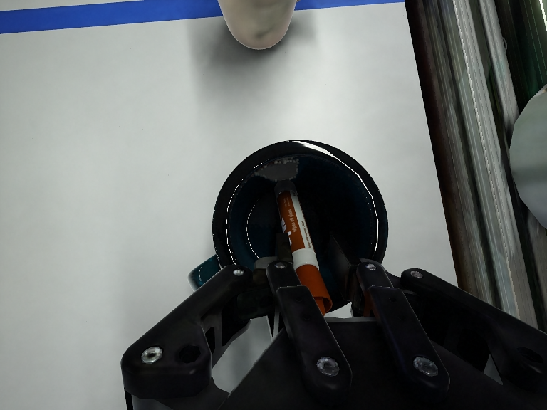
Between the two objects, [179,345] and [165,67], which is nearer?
[179,345]

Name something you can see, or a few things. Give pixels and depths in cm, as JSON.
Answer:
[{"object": "brown marker", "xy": [299, 238], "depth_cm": 17.3}]

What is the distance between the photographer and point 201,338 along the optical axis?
8.1cm

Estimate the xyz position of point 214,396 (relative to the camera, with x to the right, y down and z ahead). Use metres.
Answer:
(-0.016, 0.051, 0.074)

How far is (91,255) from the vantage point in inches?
9.60

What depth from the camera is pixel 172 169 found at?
0.26m

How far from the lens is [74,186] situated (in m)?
0.25

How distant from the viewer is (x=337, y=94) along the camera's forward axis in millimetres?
268

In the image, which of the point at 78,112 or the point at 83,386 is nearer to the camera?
the point at 83,386

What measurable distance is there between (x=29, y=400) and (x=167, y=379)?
0.869ft

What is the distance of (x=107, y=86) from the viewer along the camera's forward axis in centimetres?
26.1

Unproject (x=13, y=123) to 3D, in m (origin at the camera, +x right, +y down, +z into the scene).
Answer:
(-0.239, -0.075, 0.254)

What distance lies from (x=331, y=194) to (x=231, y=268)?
0.402 ft

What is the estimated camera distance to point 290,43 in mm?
272

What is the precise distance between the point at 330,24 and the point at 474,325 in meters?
0.29

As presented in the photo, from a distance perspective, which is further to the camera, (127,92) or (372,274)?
(127,92)

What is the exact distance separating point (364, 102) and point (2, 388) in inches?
15.95

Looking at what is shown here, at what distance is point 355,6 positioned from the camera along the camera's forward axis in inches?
10.99
